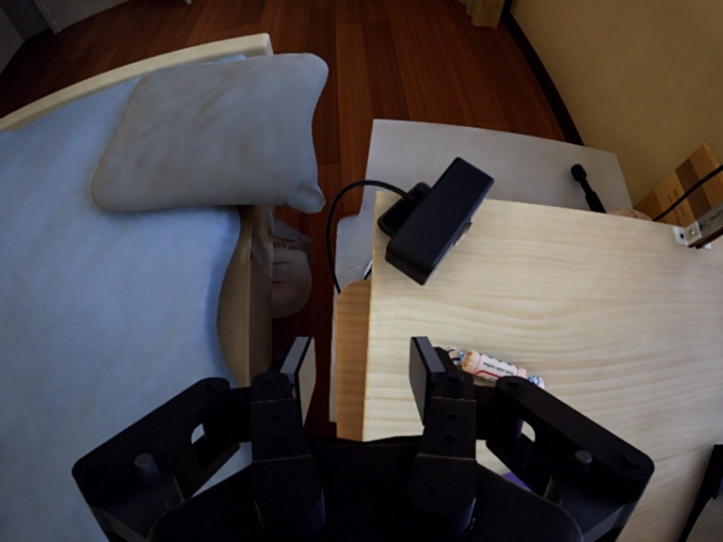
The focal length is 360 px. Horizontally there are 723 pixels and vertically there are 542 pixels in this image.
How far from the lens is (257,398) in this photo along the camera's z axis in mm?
97

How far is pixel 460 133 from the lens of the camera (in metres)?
0.647

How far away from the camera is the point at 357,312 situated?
0.242 m

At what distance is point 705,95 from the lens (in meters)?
0.490

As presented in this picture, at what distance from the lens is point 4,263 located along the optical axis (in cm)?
50.4

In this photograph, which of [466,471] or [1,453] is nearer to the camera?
[466,471]

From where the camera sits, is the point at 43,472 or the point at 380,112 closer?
the point at 43,472

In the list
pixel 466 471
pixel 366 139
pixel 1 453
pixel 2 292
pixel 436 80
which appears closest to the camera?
pixel 466 471

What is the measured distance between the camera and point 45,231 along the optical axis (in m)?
0.532

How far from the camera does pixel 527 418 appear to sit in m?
0.088

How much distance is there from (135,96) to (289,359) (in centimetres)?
70.1

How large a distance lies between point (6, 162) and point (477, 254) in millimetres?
1144

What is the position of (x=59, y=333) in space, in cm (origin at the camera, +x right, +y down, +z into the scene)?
(-50.8, 10.5, 45.4)

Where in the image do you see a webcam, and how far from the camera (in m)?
(417, 236), 0.189 m

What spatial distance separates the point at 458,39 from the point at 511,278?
61.22 inches

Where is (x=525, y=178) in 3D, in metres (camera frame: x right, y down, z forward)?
(0.306, -0.173, 0.613)

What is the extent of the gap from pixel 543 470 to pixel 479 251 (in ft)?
0.572

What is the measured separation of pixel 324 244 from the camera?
1004 millimetres
